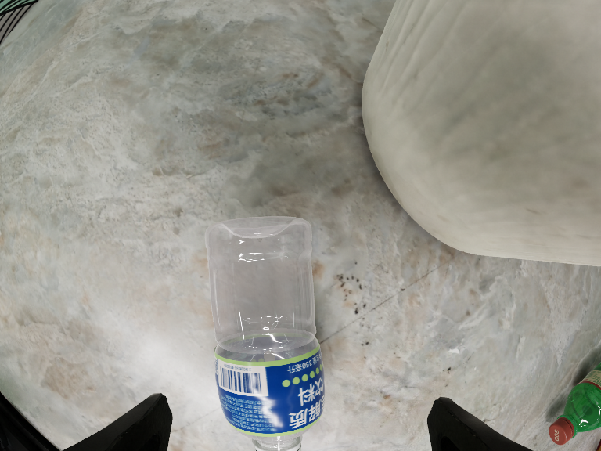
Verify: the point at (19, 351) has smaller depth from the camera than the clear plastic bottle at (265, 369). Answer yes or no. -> No.
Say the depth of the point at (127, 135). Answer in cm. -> 20.8
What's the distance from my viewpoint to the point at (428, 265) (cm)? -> 22.1
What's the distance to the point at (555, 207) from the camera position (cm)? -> 8.9
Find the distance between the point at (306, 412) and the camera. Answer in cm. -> 14.5
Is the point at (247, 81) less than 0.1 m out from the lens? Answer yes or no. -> No.
